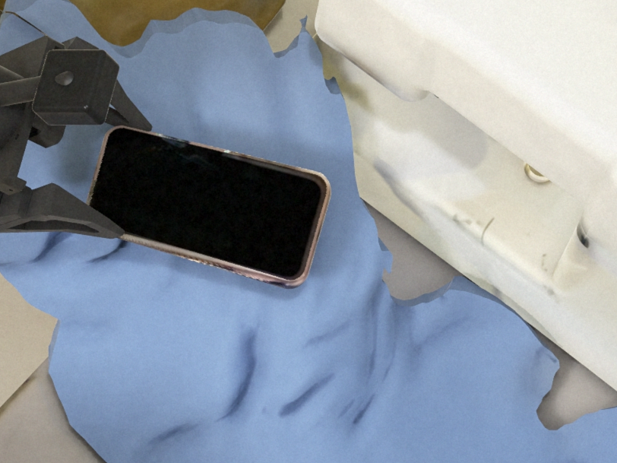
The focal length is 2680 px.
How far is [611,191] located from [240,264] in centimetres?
24.7

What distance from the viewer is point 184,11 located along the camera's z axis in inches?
73.83

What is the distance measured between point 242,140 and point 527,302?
0.747 ft

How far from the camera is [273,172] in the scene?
5.659 feet

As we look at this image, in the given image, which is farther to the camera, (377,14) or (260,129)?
(260,129)

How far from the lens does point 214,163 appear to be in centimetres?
172.4

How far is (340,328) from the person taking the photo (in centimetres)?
175.1

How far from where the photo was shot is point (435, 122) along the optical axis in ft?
5.992

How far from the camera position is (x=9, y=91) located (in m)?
1.618

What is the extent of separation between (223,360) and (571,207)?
262 mm

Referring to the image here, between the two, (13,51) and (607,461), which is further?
(607,461)

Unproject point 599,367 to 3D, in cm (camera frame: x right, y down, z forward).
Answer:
(19.9, 9.3, 183.2)

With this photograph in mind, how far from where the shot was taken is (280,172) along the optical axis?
1725mm

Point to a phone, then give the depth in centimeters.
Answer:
(281, 236), 171.0 centimeters

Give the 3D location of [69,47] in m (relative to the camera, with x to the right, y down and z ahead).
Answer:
(-0.149, -0.115, 1.668)

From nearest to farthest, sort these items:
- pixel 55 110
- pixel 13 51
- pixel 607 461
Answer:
1. pixel 55 110
2. pixel 13 51
3. pixel 607 461

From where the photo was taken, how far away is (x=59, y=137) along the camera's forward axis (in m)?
1.650

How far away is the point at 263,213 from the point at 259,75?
12.8 centimetres
